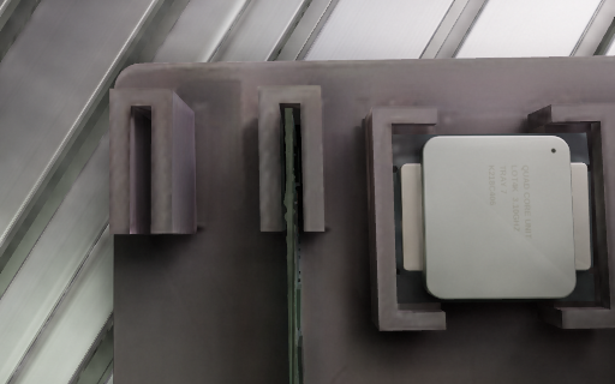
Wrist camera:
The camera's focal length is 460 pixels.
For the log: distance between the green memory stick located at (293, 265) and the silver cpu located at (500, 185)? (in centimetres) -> 5.8
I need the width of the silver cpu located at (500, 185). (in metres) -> 0.051
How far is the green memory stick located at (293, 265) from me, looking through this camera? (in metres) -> 0.103
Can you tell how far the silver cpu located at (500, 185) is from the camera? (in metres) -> 0.119
